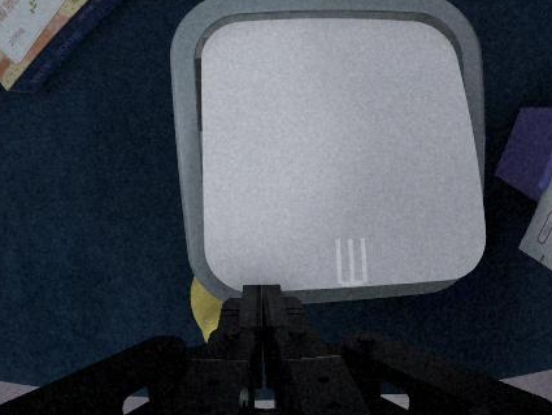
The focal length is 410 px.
[INFO] range to the white bin at (300, 86): 167 millimeters
[INFO] range to the purple holder at (530, 152): 307 millimeters
[INFO] range to the spot at pixel (466, 212): 161 millimeters
